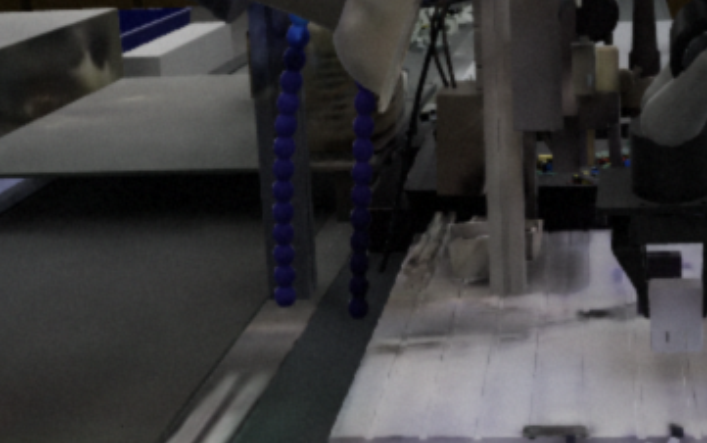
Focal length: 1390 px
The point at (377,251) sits 4.8 ft from the camera.
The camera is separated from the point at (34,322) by 4.4 ft.
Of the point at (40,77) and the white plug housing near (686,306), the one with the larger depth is the point at (40,77).
